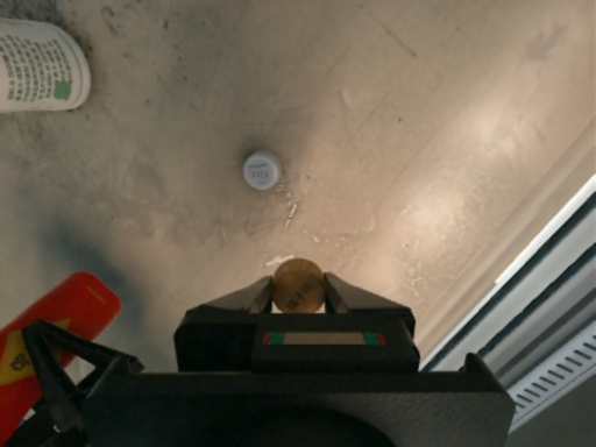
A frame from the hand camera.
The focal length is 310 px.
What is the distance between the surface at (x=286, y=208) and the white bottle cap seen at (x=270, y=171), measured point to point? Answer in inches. about 1.6 in
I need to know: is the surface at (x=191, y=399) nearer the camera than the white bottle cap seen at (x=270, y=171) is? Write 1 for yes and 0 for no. 1
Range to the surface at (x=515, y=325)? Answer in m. about 0.299 m
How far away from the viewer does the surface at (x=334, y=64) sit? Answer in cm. about 22.9 cm
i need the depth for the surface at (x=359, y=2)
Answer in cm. about 21.1 cm
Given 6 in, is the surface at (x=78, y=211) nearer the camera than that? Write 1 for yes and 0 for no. 0
